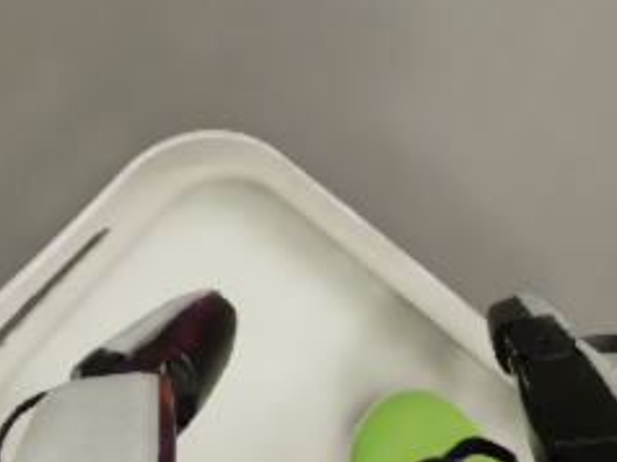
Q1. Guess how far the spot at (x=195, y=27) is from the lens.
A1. Relative to the camera, the spot at (x=195, y=27) sits at a depth of 29.4 centimetres.

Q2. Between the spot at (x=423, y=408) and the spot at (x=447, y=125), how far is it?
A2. Measured point to point, the spot at (x=447, y=125) and the spot at (x=423, y=408) are 16.1 centimetres apart.

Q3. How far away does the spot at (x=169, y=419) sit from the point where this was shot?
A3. In camera coordinates, the spot at (x=169, y=419) has a depth of 11.6 centimetres.

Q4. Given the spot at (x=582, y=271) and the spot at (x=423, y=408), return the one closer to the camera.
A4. Of the two, the spot at (x=582, y=271) and the spot at (x=423, y=408), the one nearest the camera is the spot at (x=423, y=408).

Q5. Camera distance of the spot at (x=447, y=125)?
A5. From where the picture was taken, the spot at (x=447, y=125) is about 30.3 centimetres away.

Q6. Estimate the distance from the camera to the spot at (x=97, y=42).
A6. The distance between the lens and the spot at (x=97, y=42) is 29.2 centimetres.

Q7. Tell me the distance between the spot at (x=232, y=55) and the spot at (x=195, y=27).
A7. Straight-line distance, the spot at (x=232, y=55) to the spot at (x=195, y=27): 2.7 centimetres.

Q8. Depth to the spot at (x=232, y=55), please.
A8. The spot at (x=232, y=55) lies at roughly 29.6 centimetres from the camera.

